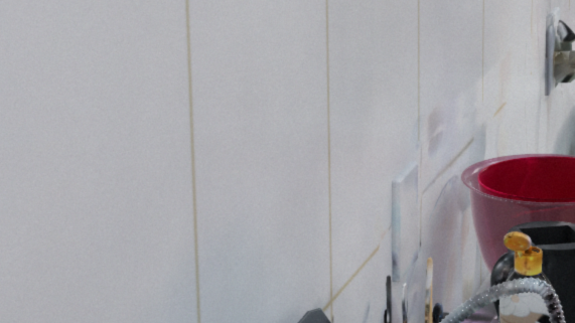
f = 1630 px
- The spot at x=573, y=180 — depth in m?
= 2.17
- What distance separates the spot at x=573, y=311 from the camera in m?
= 1.89
- Which has the larger depth value, the spot at x=544, y=186 or the spot at x=554, y=86?
= spot at x=554, y=86
